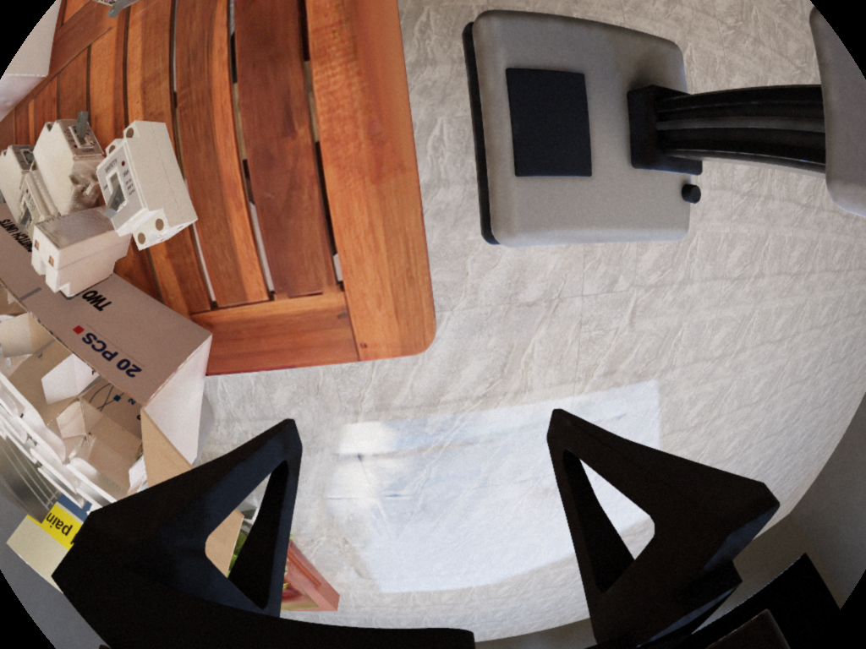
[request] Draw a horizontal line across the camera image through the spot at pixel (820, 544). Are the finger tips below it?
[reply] no
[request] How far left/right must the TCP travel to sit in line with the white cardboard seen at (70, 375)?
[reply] left by 0.229 m
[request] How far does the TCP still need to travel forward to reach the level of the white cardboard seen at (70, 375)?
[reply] ~0.031 m
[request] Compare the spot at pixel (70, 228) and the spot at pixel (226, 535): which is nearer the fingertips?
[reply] the spot at pixel (226, 535)
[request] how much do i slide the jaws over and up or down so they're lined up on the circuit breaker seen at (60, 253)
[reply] left by 0.218 m, up by 0.070 m
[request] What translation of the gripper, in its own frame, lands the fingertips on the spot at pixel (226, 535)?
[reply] left by 0.127 m, down by 0.109 m, forward by 0.012 m
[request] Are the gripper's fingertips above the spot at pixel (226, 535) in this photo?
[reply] yes
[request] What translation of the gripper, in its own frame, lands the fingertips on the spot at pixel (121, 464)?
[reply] left by 0.219 m, down by 0.078 m, forward by 0.029 m
